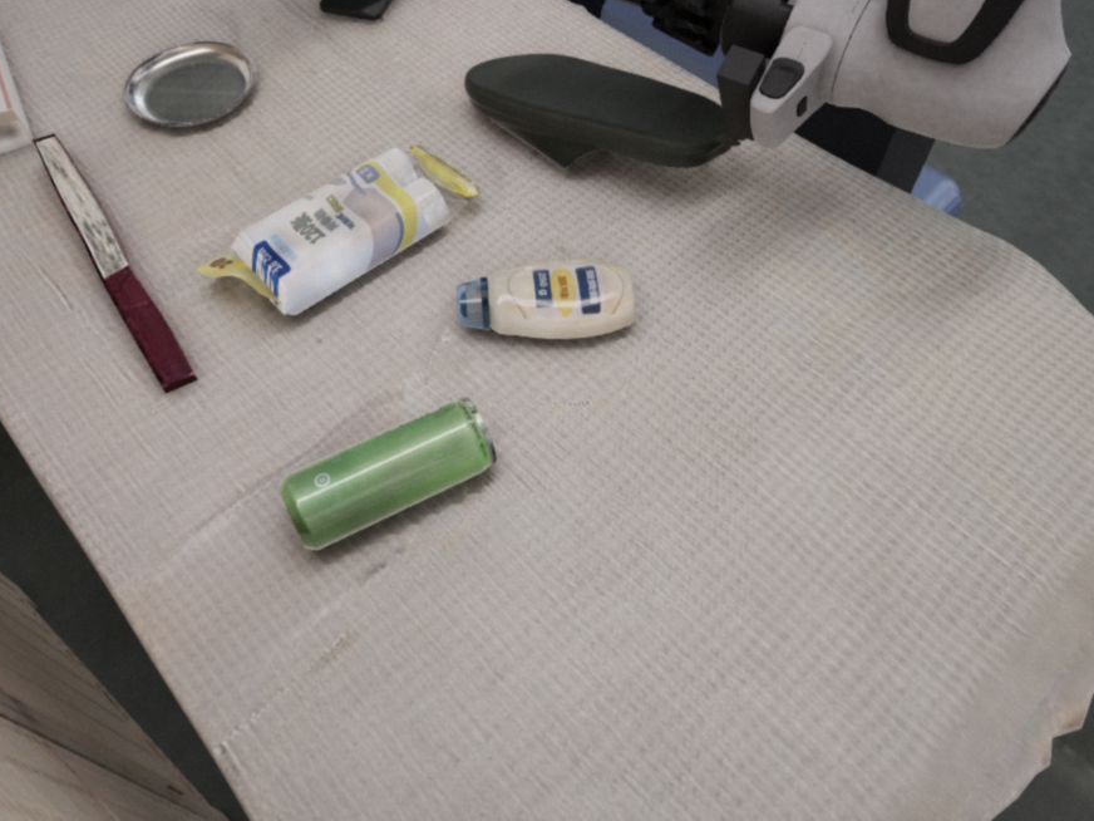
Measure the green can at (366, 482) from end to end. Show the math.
Physical size ≈ 14.6 cm
Edge pixels: (291, 517), (486, 428)
Size in the image = √((486 - 291)² + (517 - 428)²) = 214 px
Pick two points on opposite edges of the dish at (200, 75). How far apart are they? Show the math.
Physical size ≈ 13.8 cm
Edge pixels: (124, 100), (255, 67)
Size in the image = √((255 - 124)² + (100 - 67)²) = 135 px
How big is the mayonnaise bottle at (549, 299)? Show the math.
Physical size ≈ 11.7 cm
Edge pixels: (489, 299), (634, 299)
Size in the image = 634 - 489 = 145 px
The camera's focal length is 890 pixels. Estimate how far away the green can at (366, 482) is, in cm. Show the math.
Distance = focal length · physical size / size in the image = 890 · 14.6 / 214 = 60.7 cm
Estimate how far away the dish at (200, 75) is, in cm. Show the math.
Distance = focal length · physical size / size in the image = 890 · 13.8 / 135 = 91.0 cm
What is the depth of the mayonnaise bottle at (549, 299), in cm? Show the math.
Distance = focal length · physical size / size in the image = 890 · 11.7 / 145 = 71.8 cm
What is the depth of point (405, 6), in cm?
102.5
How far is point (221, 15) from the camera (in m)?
1.026
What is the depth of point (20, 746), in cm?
61.1
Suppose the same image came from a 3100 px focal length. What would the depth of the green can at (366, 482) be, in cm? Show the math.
Distance = focal length · physical size / size in the image = 3100 · 14.6 / 214 = 211.5 cm
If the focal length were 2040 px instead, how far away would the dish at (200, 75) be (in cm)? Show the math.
Distance = focal length · physical size / size in the image = 2040 · 13.8 / 135 = 208.5 cm
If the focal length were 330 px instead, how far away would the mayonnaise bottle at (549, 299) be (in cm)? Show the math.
Distance = focal length · physical size / size in the image = 330 · 11.7 / 145 = 26.6 cm
